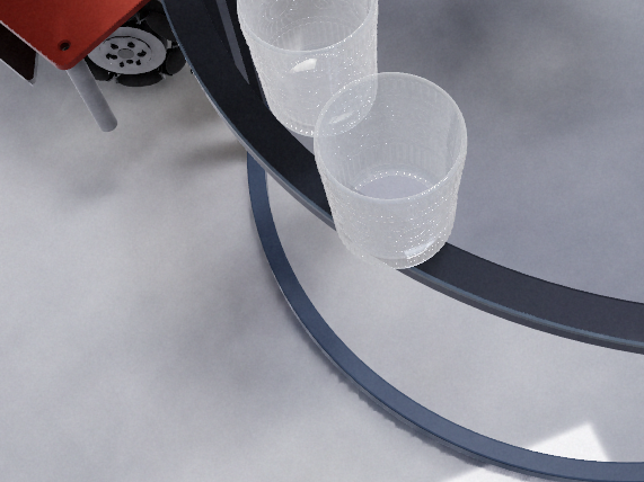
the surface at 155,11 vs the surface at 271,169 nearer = the surface at 271,169
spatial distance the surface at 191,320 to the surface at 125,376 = 9.0 centimeters
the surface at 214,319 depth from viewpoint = 101.4 centimeters
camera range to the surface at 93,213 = 108.4 centimeters
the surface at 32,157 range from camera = 112.5 centimeters
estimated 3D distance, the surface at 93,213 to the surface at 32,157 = 11.5 centimeters
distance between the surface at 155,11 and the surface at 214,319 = 34.7 centimeters
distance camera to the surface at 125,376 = 99.7 centimeters
